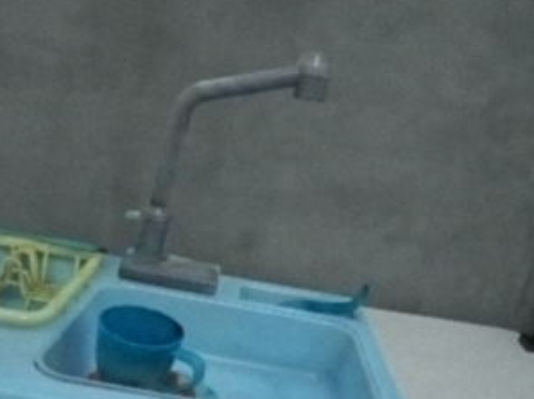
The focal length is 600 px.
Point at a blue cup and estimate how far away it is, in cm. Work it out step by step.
Position in the image: (146, 349)
Opposite edges: (96, 340), (202, 358)
Span in the image = sqrt((202 - 96)^2 + (358 - 340)^2) = 108 px
Real span ≈ 6.6 cm
Depth = focal length * real span / span in the image = 600 * 6.6 / 108 = 36.7 cm
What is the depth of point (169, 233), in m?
0.85
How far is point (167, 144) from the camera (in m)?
0.48
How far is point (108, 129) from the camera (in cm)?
80.2
